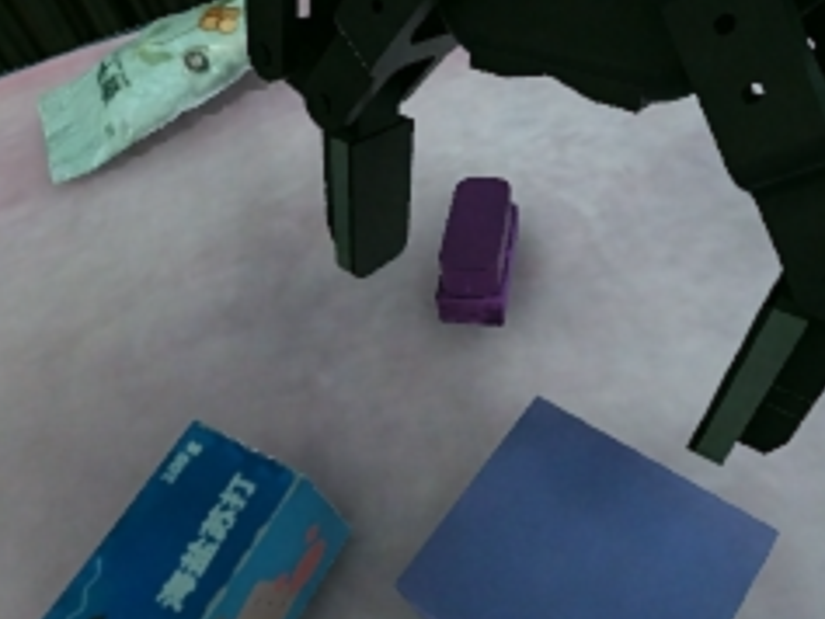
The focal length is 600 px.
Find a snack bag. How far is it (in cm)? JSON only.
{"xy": [154, 64], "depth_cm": 39.6}
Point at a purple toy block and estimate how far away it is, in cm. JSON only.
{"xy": [461, 283], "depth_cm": 26.6}
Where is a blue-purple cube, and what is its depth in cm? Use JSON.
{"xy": [565, 547], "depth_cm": 15.7}
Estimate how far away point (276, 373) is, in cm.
29.0
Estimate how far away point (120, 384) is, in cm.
30.2
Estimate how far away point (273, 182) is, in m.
0.37
